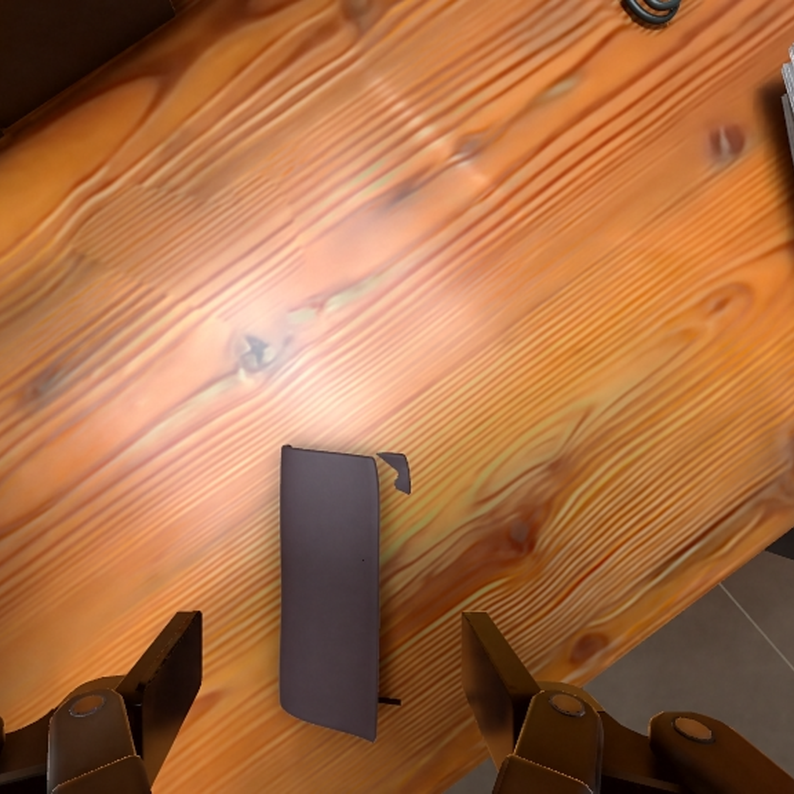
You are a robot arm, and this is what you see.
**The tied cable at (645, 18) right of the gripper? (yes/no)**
yes

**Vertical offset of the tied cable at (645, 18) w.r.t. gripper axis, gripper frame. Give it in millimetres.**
up 249

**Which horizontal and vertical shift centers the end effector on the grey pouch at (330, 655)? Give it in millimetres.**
left 1 / down 37

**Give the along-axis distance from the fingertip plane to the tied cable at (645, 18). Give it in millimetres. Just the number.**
68

